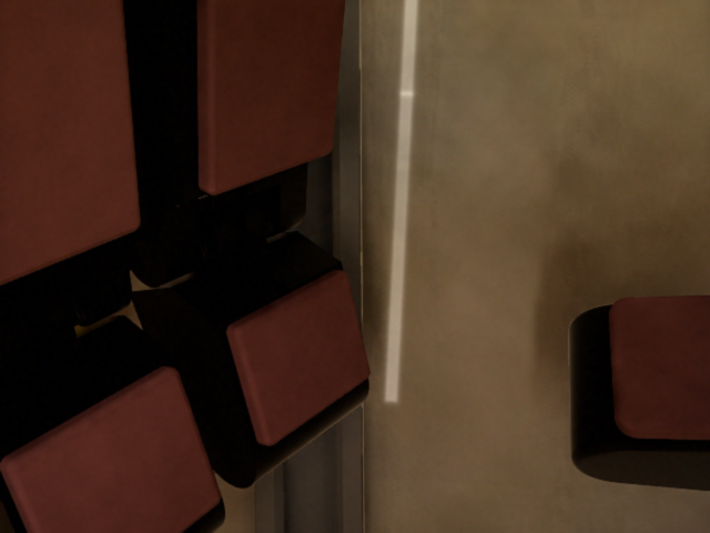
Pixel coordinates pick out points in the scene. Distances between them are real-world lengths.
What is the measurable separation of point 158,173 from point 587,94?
109 millimetres

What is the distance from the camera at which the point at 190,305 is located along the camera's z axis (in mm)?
105

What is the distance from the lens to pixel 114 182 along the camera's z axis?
8.4 cm

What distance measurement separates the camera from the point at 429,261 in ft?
0.569

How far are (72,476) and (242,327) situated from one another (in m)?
0.029

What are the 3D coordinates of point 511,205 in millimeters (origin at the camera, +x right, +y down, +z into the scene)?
(36, -14, 171)

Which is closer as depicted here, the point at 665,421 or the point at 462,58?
the point at 665,421

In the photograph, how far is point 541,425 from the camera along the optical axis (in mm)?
173

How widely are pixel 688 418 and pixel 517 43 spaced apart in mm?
98

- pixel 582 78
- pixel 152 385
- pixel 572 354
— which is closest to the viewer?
pixel 152 385

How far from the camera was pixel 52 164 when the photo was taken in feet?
0.253

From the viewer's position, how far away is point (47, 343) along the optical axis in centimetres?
9.4

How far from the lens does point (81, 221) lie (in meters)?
0.083

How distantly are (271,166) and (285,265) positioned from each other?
0.020 meters

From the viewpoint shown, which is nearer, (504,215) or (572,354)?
(572,354)

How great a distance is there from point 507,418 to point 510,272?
0.033 meters

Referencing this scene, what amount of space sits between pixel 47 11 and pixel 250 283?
5.0 cm

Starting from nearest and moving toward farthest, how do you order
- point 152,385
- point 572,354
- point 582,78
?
1. point 152,385
2. point 572,354
3. point 582,78

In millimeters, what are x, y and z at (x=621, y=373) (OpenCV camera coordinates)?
(38, 15, 108)

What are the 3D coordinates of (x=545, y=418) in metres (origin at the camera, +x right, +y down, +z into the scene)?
(0.044, 0.035, 0.173)

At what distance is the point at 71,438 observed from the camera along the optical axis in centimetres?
8.6

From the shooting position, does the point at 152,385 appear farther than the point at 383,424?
No

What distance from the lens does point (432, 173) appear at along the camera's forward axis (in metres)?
0.172
